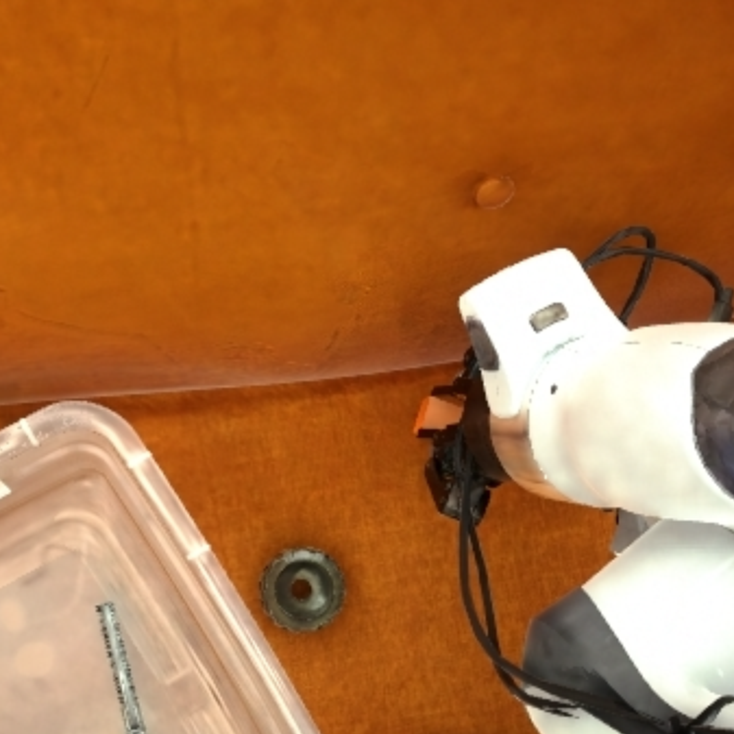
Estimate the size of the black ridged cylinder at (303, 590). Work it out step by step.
Actual size: about 6.2 cm
Endpoints: (257, 590), (346, 590)
Size in pixels = 346 - 257 = 89 px
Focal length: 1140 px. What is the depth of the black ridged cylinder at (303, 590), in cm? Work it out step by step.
Depth = focal length * actual size / size in pixels = 1140 * 6.2 / 89 = 79.4 cm
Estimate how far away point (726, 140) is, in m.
0.635
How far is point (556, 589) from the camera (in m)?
0.845
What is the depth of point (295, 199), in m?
0.611
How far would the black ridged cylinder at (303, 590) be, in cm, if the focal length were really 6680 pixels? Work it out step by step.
Depth = focal length * actual size / size in pixels = 6680 * 6.2 / 89 = 465.3 cm
